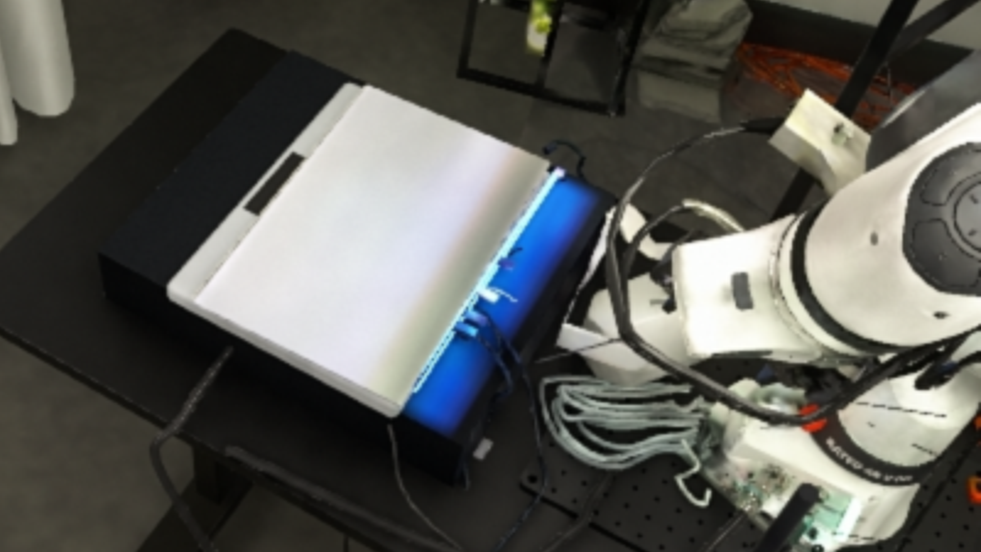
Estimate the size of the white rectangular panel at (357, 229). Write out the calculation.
Actual size ≈ 31.4 cm
Edges: (262, 179), (495, 303)
Apparent size = √((495 − 262)² + (303 − 179)²) = 264 px
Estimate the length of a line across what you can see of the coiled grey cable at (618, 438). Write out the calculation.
Actual size ≈ 15.4 cm
Edges: (552, 433), (693, 444)
Apparent size = √((693 − 552)² + (444 − 433)²) = 141 px
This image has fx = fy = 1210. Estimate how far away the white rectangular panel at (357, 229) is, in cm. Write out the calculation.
Distance = focal length × actual size / apparent size = 1210 × 31.4 / 264 = 143.9 cm
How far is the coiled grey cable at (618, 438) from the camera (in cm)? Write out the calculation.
Distance = focal length × actual size / apparent size = 1210 × 15.4 / 141 = 132.2 cm
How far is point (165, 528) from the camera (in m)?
2.058
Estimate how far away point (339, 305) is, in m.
1.315
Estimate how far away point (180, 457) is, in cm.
225.5
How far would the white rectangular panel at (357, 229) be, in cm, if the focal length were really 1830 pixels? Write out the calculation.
Distance = focal length × actual size / apparent size = 1830 × 31.4 / 264 = 217.7 cm
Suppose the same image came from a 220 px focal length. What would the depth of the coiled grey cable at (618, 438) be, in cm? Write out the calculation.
Distance = focal length × actual size / apparent size = 220 × 15.4 / 141 = 24.0 cm
